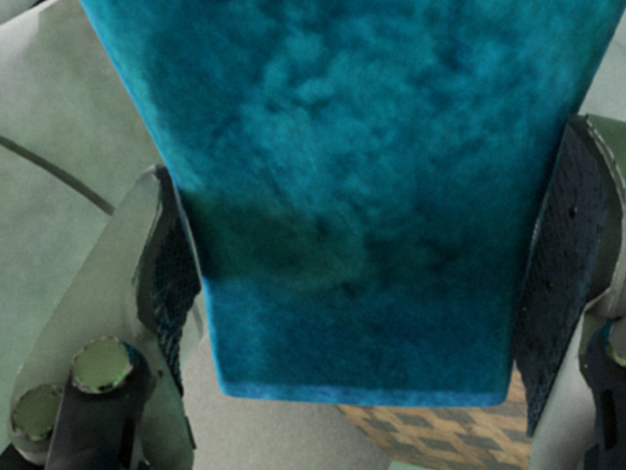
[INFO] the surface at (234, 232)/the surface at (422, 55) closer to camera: The surface at (422, 55)
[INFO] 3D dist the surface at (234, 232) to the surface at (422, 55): 4.6 cm
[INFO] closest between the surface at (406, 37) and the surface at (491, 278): The surface at (406, 37)
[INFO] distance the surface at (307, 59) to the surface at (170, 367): 5.1 cm
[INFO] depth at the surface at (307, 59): 9.5 cm
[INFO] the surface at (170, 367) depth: 10.7 cm
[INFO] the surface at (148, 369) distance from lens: 9.0 cm
